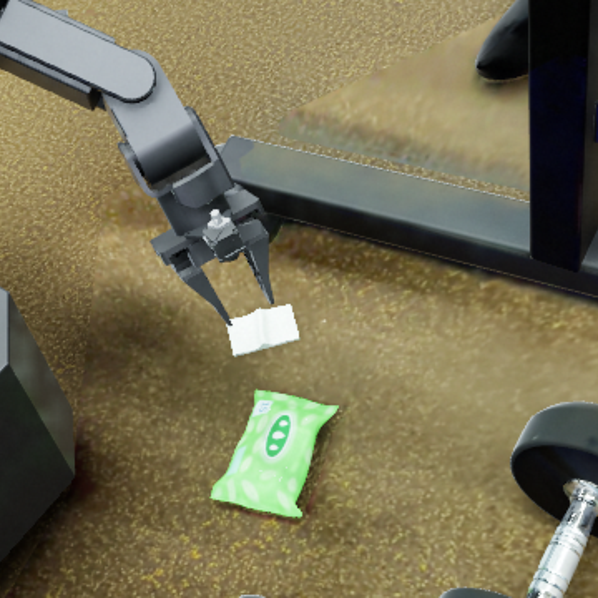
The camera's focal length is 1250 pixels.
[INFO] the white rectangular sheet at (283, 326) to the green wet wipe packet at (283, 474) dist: 0.21 m
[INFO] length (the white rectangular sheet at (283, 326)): 0.08 m
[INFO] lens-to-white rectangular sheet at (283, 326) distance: 1.41 m
